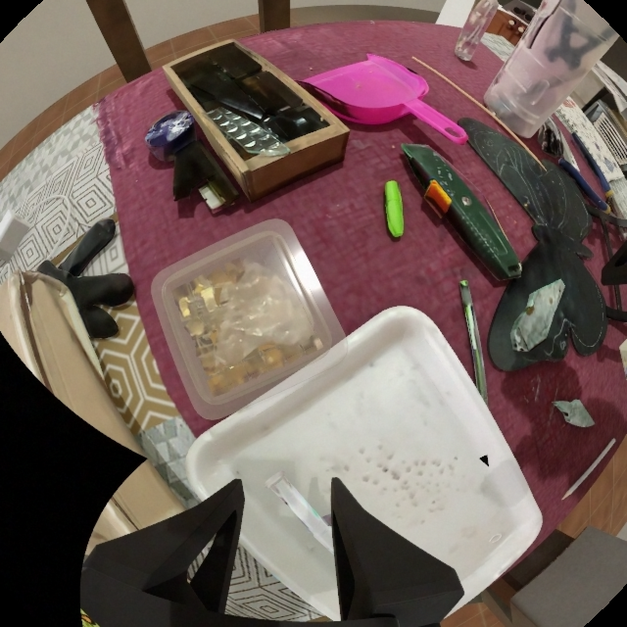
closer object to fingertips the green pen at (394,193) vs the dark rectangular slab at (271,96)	the green pen
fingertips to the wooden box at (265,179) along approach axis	122 millimetres
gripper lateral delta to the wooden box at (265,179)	left: 25 millimetres
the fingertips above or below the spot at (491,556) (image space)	above
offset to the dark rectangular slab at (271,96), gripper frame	left: 26 millimetres, up: 258 millimetres and forward: 139 millimetres
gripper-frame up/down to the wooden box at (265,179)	up: 165 millimetres
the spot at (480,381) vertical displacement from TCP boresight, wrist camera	up: 8 millimetres
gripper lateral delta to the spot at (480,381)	right: 147 millimetres
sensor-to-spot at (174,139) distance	211 millimetres
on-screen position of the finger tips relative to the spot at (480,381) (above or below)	below
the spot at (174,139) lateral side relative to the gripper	left
